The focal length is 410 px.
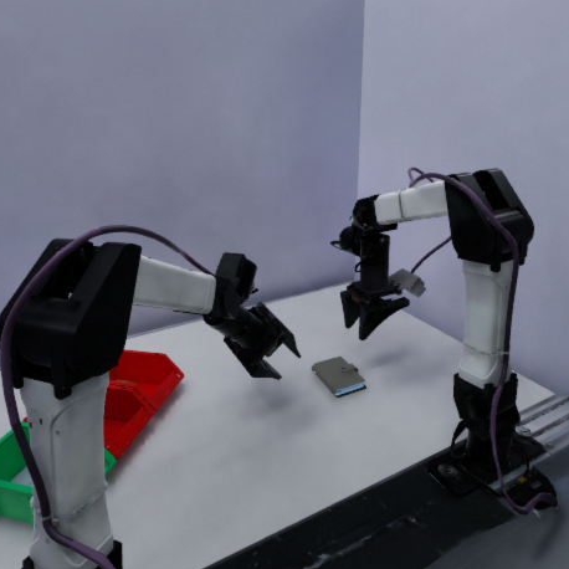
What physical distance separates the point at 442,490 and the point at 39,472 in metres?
0.56

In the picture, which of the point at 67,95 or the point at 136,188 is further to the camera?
the point at 136,188

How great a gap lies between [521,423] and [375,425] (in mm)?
271

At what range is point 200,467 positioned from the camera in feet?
2.31

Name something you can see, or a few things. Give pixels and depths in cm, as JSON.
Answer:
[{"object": "card holder", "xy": [347, 378], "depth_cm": 87.6}, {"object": "red bin", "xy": [157, 377], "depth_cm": 91.2}]

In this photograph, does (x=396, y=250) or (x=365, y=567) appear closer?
(x=365, y=567)

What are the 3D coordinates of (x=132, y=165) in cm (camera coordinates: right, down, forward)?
(-38.4, -30.0, 103.3)

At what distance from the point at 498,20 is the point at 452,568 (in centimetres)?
94.2

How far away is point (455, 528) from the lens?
58.0 cm

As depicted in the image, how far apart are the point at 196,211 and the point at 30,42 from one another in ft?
1.69

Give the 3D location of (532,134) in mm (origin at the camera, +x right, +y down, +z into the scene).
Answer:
(478, -290, 794)

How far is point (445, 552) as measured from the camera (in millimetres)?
550

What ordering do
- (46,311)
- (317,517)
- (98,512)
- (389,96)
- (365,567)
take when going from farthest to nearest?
(389,96) → (317,517) → (365,567) → (98,512) → (46,311)

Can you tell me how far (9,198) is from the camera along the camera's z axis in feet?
3.10

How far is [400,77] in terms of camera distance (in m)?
1.07

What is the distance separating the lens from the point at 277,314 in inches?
47.98

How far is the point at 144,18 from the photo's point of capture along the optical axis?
935mm

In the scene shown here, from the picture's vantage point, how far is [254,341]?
712 millimetres
